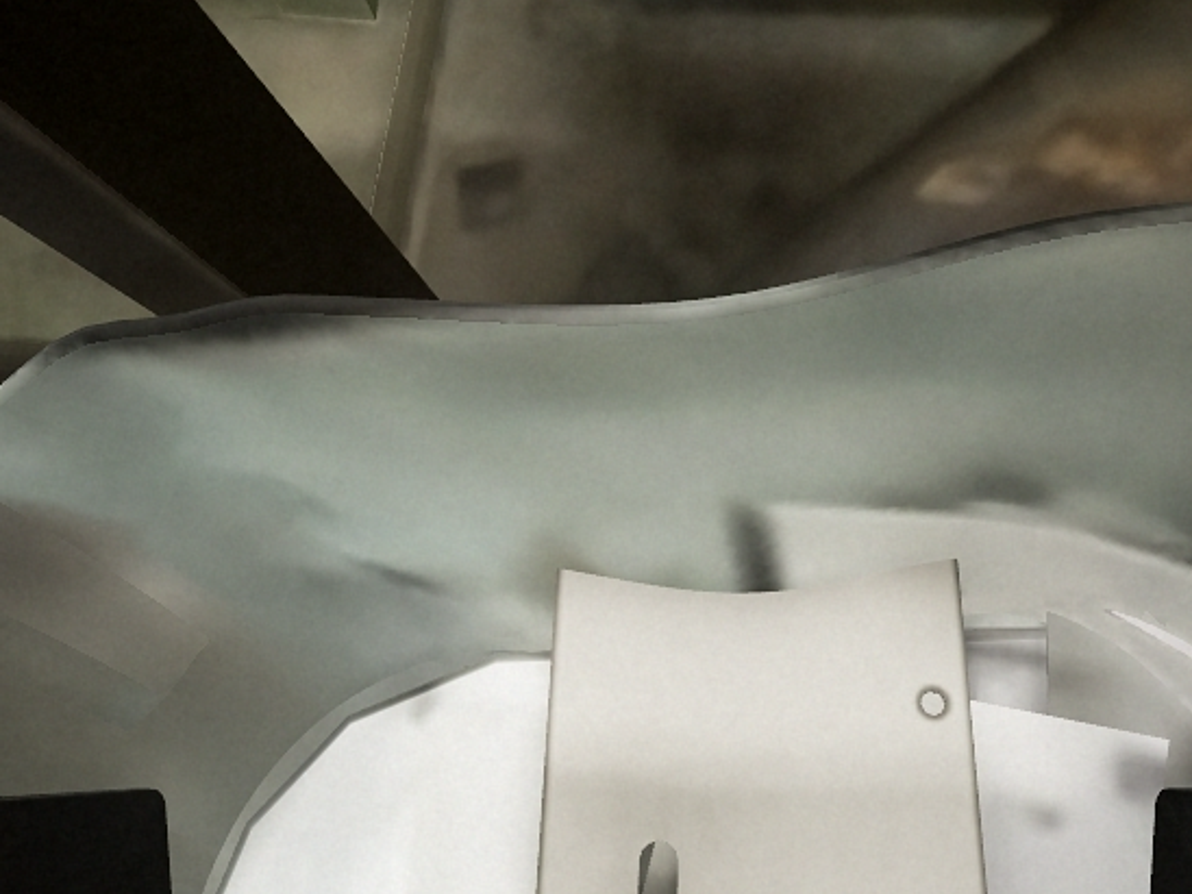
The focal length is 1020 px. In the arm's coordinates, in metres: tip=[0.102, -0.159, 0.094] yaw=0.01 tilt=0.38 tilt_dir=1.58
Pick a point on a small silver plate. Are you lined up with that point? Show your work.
Small silver plate: pixel (671, 710)
Going straight down, the gripper lands at: (678, 813)
Error right in the picture ≈ -0.002 m
Error up in the picture ≈ 0.017 m
Picture right, in the arm's axes = (cos(yaw), sin(yaw)) = (cos(0.01), sin(0.01)) = (1.000, 0.010)
Picture up, in the arm's axes = (-sin(yaw), cos(yaw)) = (-0.010, 1.000)
Move = error right * picture right + error up * picture up = -0.002 * (1.000, 0.010) + 0.017 * (-0.010, 1.000) = (-0.002, 0.017) m
Target = tip + move = (0.102, -0.159) + (-0.002, 0.017) = (0.100, -0.142) m
Distance to move = sqrt((-0.002)^2 + 0.017^2) = 0.017 m
Lined up (within 0.02 m)? 0.017 < 0.02, so yes
